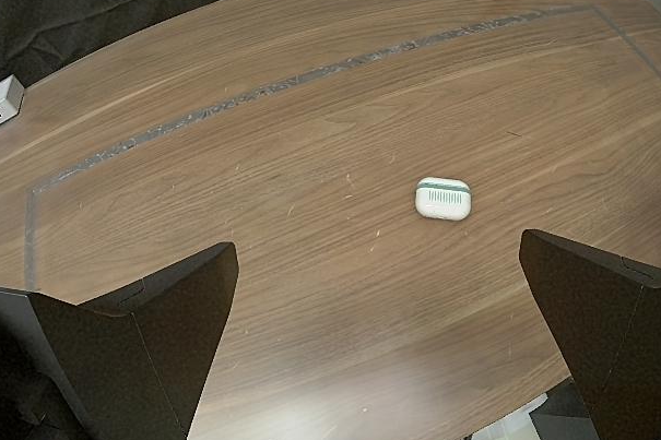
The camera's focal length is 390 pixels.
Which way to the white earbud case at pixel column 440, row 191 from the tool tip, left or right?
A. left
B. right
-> B.
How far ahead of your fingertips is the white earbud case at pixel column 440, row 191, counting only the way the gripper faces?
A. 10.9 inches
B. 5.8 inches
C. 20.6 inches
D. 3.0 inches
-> A.
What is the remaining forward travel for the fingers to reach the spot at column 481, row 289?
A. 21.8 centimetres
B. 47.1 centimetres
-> A.
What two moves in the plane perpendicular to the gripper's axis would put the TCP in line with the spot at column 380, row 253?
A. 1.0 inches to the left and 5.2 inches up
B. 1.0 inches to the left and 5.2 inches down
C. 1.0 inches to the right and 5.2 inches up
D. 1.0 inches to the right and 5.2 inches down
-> D.
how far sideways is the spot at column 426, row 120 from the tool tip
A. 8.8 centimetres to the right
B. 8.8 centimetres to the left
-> A.
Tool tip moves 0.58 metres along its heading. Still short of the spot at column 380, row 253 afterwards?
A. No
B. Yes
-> A.
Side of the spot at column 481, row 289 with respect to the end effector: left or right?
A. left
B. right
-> B.
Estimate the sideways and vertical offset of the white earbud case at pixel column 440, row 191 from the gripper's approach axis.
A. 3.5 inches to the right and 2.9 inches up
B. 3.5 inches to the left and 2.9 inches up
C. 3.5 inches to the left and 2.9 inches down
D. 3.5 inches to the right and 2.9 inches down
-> D.
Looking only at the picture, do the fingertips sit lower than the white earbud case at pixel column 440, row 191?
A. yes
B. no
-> A.
